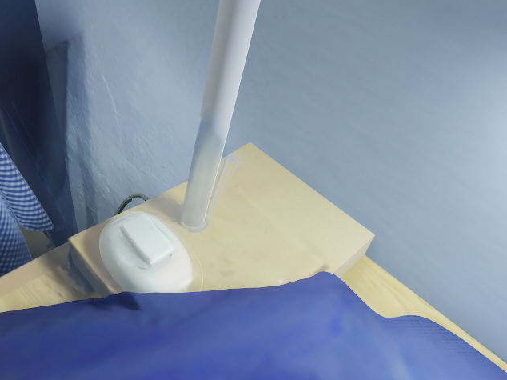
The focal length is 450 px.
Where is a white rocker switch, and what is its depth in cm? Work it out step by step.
Position in the image: (146, 235)
Opposite edges: (130, 220), (163, 260)
Apparent size = √((163 − 130)² + (260 − 220)²) = 52 px
Real size ≈ 3.3 cm
Distance = focal length × real size ÷ apparent size = 450 × 3.3 ÷ 52 = 28.6 cm
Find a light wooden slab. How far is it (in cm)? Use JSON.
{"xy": [234, 196], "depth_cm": 34.9}
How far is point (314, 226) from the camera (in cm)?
33.6
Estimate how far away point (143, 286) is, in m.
0.265
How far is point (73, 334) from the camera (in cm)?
25.9
